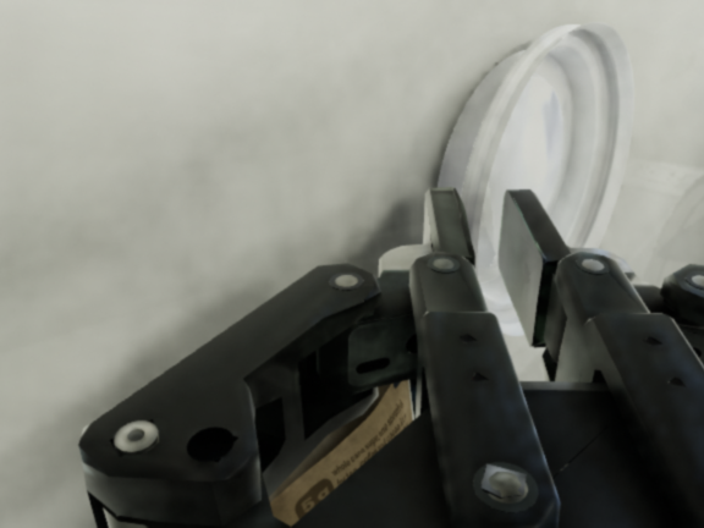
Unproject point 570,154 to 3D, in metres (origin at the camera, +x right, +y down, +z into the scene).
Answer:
(0.075, -0.038, 0.234)

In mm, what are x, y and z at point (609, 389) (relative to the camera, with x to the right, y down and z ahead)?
(38, 19, 100)

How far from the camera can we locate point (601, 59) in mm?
209

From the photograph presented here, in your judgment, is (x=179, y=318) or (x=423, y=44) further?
(x=423, y=44)

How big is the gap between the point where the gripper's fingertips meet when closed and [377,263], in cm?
2.8

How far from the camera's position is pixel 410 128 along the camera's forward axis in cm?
17.0

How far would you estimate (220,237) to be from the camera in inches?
5.47

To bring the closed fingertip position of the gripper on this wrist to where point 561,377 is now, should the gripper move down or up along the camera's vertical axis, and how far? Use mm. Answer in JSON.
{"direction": "down", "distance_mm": 31}

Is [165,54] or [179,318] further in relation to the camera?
[179,318]

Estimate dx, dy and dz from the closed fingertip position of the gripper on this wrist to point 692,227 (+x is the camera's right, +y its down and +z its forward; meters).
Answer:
(0.153, -0.009, 0.197)

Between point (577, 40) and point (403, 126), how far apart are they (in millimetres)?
65

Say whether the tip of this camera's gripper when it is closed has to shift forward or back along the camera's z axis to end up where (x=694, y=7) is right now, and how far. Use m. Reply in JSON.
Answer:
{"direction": "forward", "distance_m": 0.100}

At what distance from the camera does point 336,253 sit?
16.6 centimetres

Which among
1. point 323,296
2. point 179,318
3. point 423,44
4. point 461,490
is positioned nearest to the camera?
point 461,490

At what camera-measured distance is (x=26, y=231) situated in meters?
0.110

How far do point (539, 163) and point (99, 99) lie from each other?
147 mm

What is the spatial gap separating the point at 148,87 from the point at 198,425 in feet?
0.199

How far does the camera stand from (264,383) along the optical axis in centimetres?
10.2

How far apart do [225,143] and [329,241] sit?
41 millimetres

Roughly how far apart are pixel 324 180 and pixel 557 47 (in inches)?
3.20

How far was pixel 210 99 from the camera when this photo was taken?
126mm

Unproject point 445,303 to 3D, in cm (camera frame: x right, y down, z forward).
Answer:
(1.6, 0.7, 11.3)

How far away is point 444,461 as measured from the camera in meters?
0.079

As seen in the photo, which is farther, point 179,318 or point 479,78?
point 479,78

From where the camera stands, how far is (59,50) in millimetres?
104

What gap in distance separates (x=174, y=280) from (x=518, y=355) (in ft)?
0.544

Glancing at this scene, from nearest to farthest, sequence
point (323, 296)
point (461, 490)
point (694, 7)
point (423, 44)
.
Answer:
point (461, 490)
point (323, 296)
point (423, 44)
point (694, 7)
